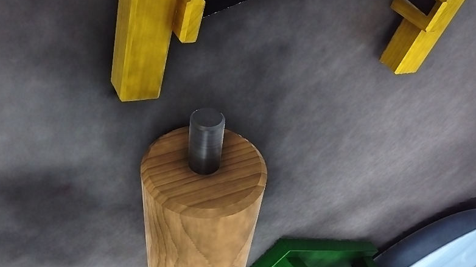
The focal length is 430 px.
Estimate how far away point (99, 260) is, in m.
0.190
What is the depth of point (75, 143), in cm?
13.4
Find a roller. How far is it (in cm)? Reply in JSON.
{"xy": [192, 204], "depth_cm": 12.2}
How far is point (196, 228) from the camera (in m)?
0.125
